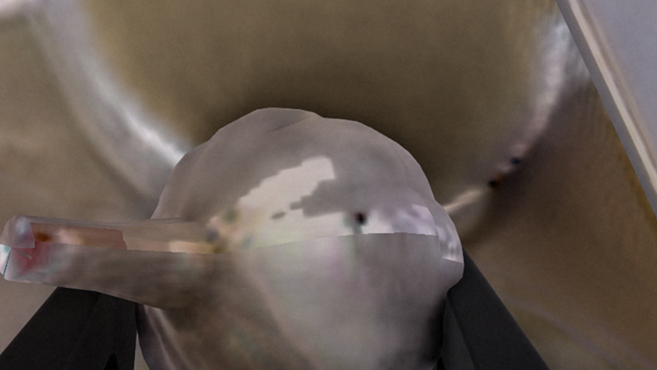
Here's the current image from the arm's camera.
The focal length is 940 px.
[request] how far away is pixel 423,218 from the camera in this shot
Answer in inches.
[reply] about 4.1 in
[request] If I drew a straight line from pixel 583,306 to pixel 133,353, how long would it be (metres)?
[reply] about 0.065 m
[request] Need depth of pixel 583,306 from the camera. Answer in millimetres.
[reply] about 139 mm
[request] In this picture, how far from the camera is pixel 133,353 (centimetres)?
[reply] about 12.3 cm
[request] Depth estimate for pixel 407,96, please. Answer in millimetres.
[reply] about 129 mm
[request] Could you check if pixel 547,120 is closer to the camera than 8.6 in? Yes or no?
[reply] yes
